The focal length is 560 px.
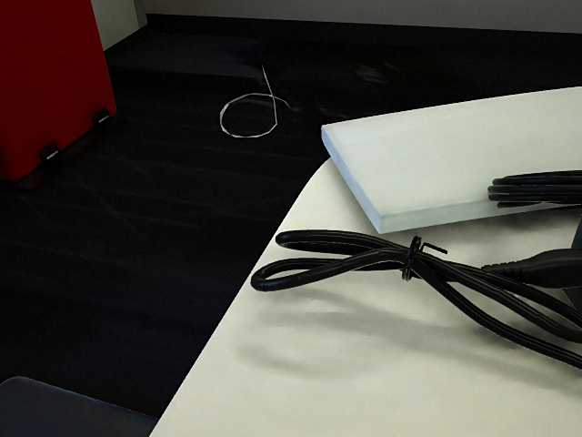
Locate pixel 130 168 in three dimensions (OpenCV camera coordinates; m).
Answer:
(-0.534, -0.165, 1.848)

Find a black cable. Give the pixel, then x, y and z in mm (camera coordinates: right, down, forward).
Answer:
(569, 185), at (114, -14, 227)

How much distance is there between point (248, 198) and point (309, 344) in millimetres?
1456

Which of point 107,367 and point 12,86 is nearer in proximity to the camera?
point 107,367

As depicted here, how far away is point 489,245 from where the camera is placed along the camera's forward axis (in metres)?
0.27

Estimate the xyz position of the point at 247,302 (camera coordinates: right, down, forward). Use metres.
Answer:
(-0.019, 0.037, 0.247)

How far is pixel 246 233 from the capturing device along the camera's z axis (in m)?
1.53

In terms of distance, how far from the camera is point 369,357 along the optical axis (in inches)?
8.64

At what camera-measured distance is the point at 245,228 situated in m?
1.55

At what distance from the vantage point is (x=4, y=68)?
5.415 ft

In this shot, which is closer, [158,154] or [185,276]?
[185,276]

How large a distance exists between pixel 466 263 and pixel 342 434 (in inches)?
4.30

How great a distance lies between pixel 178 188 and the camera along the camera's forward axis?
1738mm

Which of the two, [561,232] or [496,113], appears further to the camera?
[496,113]

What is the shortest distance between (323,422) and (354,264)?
0.188ft

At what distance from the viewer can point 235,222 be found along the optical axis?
1576mm

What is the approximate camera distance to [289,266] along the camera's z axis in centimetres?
23.0
